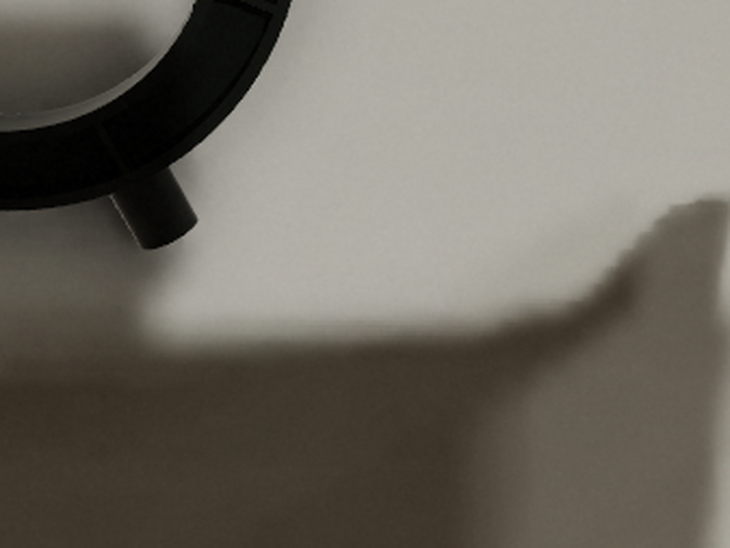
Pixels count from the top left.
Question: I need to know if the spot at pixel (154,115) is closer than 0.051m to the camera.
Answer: No

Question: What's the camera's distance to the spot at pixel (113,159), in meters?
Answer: About 0.120m

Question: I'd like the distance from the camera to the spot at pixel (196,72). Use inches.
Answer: About 4.8in

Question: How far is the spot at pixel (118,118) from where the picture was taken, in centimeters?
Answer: About 12.3cm

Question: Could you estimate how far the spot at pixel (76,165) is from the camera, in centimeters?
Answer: About 12.4cm

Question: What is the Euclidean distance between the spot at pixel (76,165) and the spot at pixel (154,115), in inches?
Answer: About 0.4in

